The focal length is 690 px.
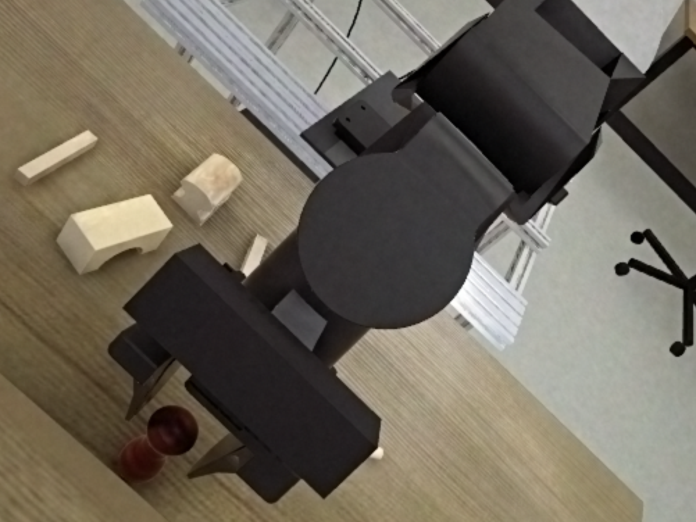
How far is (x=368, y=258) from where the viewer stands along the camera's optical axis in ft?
0.727

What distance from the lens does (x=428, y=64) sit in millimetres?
287

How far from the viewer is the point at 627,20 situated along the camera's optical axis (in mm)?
285

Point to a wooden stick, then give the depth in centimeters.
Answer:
(72,152), 49.8 centimeters

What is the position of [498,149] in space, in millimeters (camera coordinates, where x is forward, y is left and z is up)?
(284, -63, 47)

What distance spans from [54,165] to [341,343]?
0.287 metres

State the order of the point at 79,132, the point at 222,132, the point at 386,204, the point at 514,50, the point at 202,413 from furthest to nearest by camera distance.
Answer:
the point at 222,132 > the point at 79,132 > the point at 202,413 > the point at 514,50 > the point at 386,204

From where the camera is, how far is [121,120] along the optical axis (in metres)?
0.557

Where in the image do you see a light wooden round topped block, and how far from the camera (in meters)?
(225, 178), 0.544 meters

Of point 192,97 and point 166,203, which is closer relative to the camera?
point 166,203

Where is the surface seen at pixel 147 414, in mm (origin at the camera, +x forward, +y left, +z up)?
(432, 120, -92)

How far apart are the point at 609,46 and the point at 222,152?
0.388m

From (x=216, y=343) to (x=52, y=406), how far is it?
222 mm

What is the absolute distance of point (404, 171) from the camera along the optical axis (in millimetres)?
216

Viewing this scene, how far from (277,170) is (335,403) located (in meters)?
0.430

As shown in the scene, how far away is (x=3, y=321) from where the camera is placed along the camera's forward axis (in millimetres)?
414

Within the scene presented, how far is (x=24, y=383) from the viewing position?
40.1cm

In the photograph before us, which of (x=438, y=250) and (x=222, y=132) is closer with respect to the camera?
(x=438, y=250)

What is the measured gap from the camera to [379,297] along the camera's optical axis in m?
0.223
